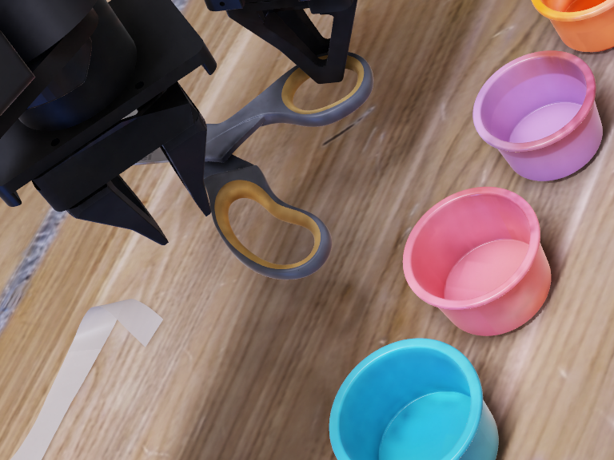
Operator: the depth at the grey scissors at (x=221, y=173)?
Robot: Depth: 61.4 cm.
Operator: Depth estimate for the pink cup at (x=493, y=273), please.
Robot: I'd say 59.9 cm.
Operator: how far away is the purple cup at (x=553, y=121) from the camera in this shot
Robot: About 63.7 cm.
